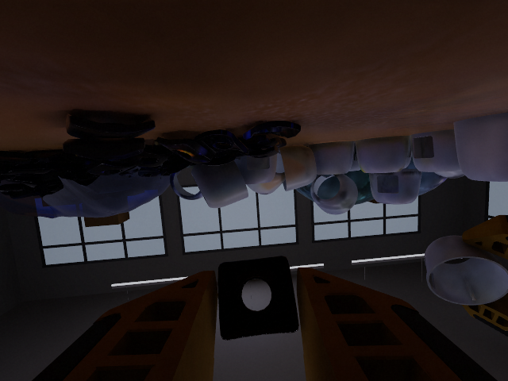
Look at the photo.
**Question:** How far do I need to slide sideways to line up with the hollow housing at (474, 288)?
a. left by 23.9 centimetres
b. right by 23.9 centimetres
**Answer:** b

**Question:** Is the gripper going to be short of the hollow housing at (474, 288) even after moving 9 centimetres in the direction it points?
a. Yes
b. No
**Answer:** a

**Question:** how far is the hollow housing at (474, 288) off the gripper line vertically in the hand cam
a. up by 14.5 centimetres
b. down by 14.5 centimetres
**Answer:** b

